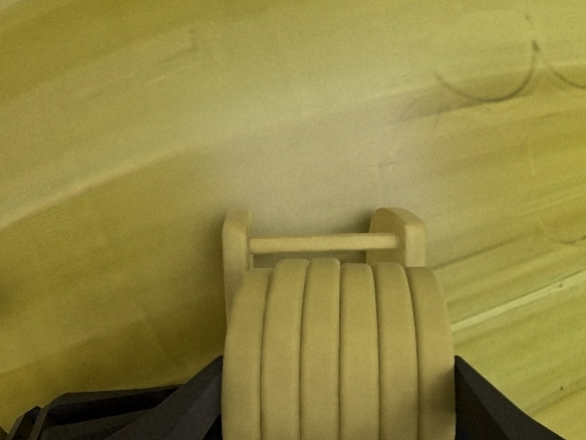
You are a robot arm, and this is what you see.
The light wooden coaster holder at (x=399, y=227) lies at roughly 16.8 cm from the camera.
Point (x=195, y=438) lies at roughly 7.6 cm from the camera.
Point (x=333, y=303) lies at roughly 10.4 cm from the camera.
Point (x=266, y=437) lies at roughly 9.0 cm from the camera.
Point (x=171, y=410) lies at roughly 7.4 cm from the camera.
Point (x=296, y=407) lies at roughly 9.1 cm from the camera.
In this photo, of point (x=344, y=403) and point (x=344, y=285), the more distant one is point (x=344, y=285).
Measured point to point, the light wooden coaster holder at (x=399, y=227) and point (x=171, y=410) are 11.9 cm apart.
